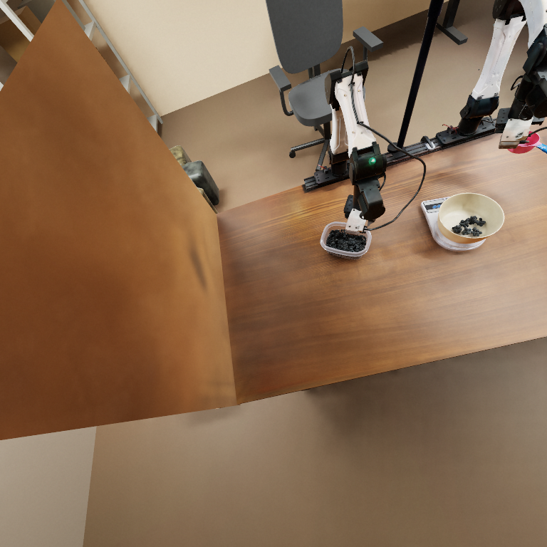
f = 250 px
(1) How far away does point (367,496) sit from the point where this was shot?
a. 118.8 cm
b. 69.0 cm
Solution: a
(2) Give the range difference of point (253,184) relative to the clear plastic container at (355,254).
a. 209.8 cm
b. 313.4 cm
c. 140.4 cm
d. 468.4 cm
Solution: c
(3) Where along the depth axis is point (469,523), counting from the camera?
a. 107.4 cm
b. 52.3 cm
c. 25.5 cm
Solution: a
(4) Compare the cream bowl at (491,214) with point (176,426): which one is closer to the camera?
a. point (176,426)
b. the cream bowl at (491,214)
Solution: b
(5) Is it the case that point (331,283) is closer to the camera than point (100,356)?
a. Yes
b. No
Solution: b
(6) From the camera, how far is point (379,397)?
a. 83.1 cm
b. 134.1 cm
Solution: b
